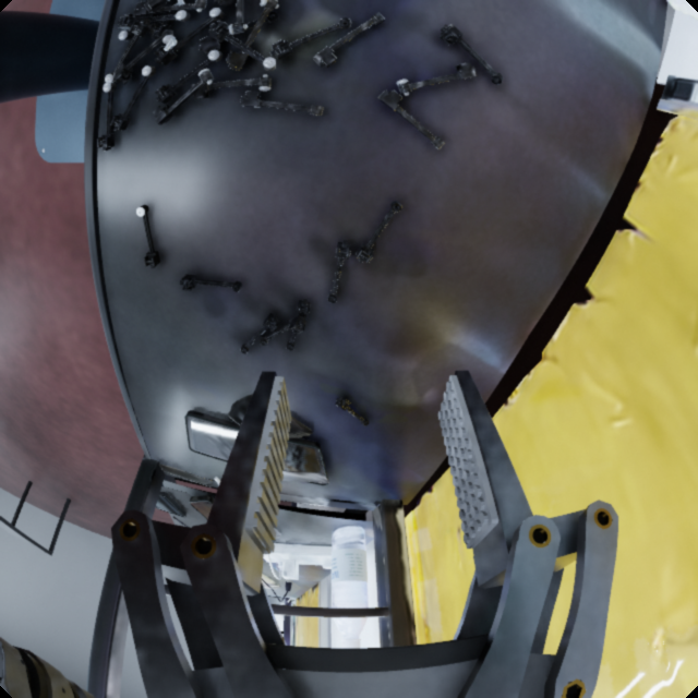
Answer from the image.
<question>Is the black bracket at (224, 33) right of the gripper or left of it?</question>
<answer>left</answer>
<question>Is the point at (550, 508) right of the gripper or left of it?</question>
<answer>right</answer>
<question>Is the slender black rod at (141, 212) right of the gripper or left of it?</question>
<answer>left</answer>
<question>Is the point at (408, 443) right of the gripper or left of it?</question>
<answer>right</answer>
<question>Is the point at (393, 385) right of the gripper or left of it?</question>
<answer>right</answer>
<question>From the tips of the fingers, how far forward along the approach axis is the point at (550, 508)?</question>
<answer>approximately 1.9 cm</answer>
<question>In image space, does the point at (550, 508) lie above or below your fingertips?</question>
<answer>below</answer>
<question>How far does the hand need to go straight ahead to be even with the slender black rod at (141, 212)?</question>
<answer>approximately 12.8 cm</answer>
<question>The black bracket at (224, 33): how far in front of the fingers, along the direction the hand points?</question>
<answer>approximately 12.2 cm</answer>
